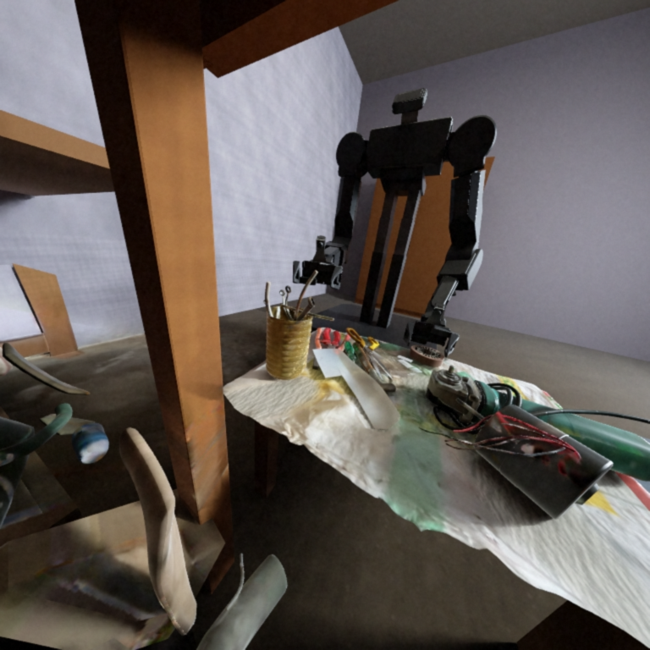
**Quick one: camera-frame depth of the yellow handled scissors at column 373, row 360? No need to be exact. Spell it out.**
fifty-one centimetres

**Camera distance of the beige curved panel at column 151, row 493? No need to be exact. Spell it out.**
fourteen centimetres

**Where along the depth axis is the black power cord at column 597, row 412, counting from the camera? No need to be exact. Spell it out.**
thirty-two centimetres

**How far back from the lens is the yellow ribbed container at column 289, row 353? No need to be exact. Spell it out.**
thirty-eight centimetres

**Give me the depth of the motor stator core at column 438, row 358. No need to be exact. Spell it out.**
fifty-five centimetres

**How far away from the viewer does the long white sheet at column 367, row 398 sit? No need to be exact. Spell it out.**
thirty-eight centimetres

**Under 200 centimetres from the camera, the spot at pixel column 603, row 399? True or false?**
true

